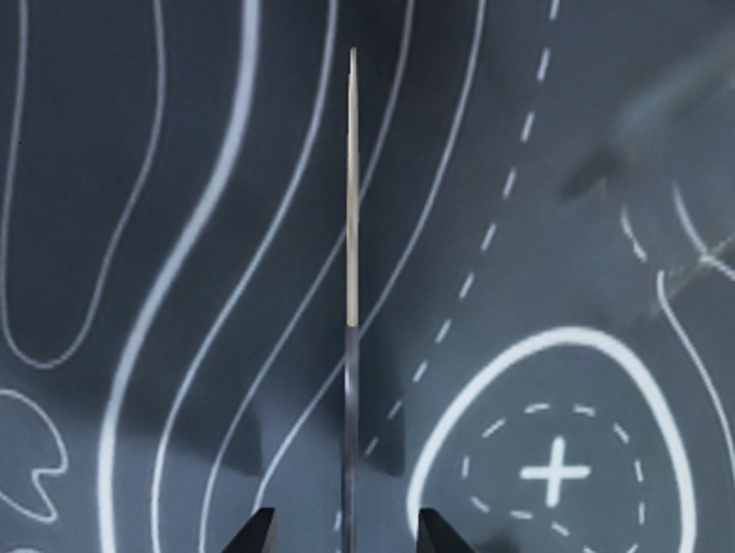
the thin rod at (349, 416) z-depth = 11 centimetres
sensor-to-surface at (213, 246) distance = 10 centimetres
depth at the surface at (688, 470) = 12 centimetres
the surface at (496, 251) distance to camera = 10 centimetres
the surface at (217, 6) camera range = 9 centimetres
the surface at (556, 463) depth estimate = 12 centimetres
3D distance between the thin rod at (349, 416) and the surface at (496, 251) = 4 centimetres
